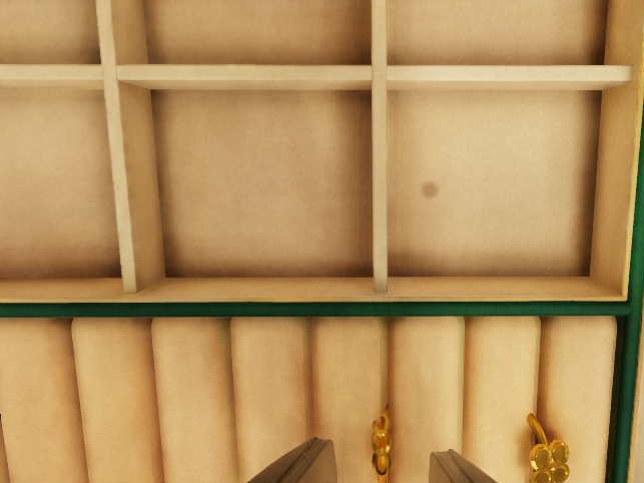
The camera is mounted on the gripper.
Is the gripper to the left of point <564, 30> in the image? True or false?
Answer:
true
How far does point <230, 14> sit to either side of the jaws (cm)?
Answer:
Looks like 3.0 centimeters left.
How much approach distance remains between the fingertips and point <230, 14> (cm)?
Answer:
6.0 centimeters along the approach axis.
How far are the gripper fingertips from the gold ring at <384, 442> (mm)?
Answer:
12 millimeters away.
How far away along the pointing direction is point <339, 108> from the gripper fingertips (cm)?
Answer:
It's 5.2 centimeters.
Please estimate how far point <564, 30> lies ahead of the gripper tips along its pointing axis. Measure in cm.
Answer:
Roughly 5.9 centimeters ahead of the tips.
